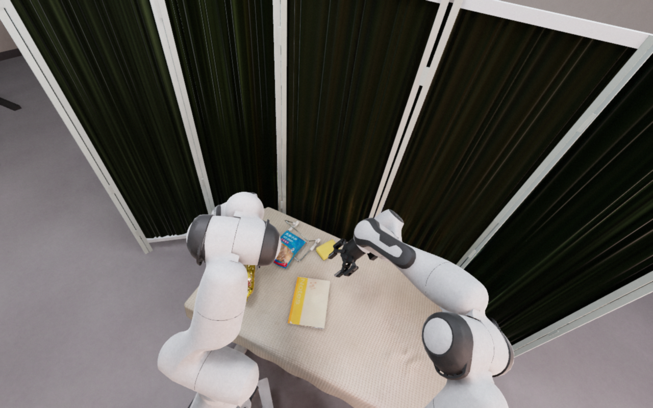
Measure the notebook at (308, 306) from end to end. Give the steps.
Real span ≈ 20.9 cm
Edge pixels: (305, 326), (313, 278)
Apparent span = √((313 - 305)² + (326 - 278)²) = 49 px
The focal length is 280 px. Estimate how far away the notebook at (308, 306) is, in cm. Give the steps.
Distance = focal length × real span / apparent span = 280 × 20.9 / 49 = 119.4 cm
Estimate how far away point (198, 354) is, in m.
0.636
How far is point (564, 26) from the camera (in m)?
0.733
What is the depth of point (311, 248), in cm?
138.7
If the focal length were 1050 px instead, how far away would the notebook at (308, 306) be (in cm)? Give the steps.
Distance = focal length × real span / apparent span = 1050 × 20.9 / 49 = 447.9 cm
